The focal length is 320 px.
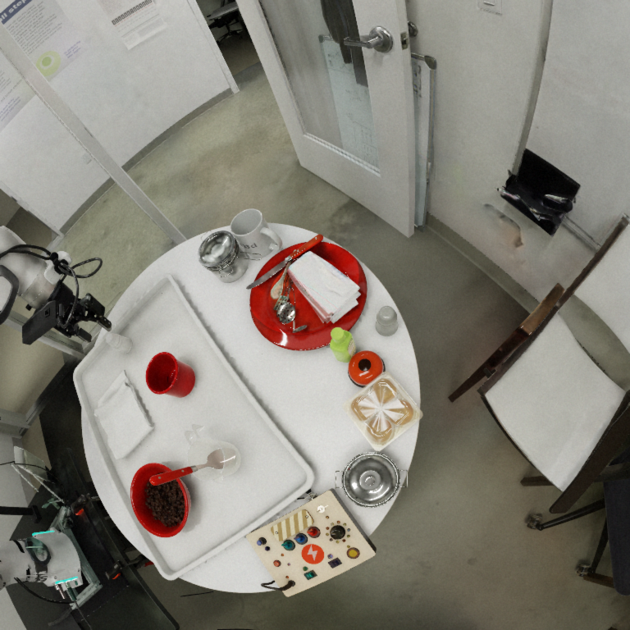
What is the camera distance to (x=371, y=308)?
0.637 meters

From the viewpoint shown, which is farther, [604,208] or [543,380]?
[543,380]

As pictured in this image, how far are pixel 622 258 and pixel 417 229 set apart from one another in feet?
3.442

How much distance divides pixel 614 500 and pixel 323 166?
1991 millimetres

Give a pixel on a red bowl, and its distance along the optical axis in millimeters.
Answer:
(141,497), 543 millimeters

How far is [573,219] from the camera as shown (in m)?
0.718

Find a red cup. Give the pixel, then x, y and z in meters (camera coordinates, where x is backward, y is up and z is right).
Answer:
(180, 373), at (-0.606, -0.121, -0.278)

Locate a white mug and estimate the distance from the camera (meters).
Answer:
[252,223], 0.746 meters

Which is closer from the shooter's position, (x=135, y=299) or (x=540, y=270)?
(x=135, y=299)

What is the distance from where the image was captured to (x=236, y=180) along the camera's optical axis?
6.678ft

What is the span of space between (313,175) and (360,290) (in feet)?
4.910

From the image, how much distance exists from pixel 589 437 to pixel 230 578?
3.380 ft

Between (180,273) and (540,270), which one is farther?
(540,270)

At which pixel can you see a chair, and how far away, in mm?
[565,437], 680 mm

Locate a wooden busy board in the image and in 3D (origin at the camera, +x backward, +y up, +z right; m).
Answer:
[308,550], at (-0.452, -0.417, -0.011)

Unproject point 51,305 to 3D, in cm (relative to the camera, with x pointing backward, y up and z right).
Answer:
(-42.0, 1.7, -46.5)

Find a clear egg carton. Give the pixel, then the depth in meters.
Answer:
(391, 413), 0.482 meters

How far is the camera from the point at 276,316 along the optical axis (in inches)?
26.68

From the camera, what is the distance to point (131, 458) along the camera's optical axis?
0.622 m

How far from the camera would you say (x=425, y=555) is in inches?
37.51

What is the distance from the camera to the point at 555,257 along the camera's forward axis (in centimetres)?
90.2

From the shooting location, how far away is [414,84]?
34.20 inches

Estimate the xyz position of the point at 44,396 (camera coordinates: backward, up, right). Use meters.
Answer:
(-1.712, -0.617, -2.043)
